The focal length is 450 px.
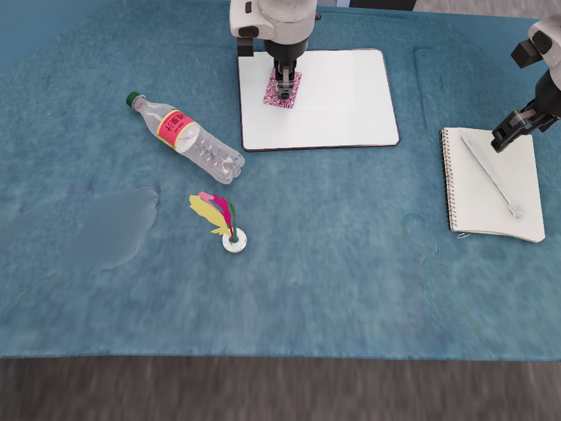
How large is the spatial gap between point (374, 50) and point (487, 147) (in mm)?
300

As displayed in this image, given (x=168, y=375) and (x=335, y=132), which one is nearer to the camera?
(x=335, y=132)

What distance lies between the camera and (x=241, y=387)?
138.3cm

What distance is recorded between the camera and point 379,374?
1.406 m

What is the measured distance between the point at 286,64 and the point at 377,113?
0.223m

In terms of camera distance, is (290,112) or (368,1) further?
(368,1)

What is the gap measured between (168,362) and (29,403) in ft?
1.326

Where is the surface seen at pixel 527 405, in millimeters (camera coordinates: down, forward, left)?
(605, 1385, -766)

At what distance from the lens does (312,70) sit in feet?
2.977

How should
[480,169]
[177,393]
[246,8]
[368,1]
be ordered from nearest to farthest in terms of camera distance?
[246,8], [480,169], [368,1], [177,393]

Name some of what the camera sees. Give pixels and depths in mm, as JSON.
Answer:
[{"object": "white board", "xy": [335, 108], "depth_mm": 876}, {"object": "white spiral notebook", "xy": [465, 195], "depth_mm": 810}, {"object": "long slim rod", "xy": [517, 207], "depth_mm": 788}, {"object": "colourful feather shuttlecock", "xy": [235, 245], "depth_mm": 760}, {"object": "clear plastic bottle", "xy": [220, 153], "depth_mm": 770}]

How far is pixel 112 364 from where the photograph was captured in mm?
1396

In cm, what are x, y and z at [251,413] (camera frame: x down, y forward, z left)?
(60.4, 135.7, 8.5)

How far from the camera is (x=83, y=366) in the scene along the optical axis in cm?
139.2

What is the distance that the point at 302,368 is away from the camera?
4.617ft

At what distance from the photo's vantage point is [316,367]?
1409 mm

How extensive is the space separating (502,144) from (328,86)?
0.358m

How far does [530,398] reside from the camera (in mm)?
1393
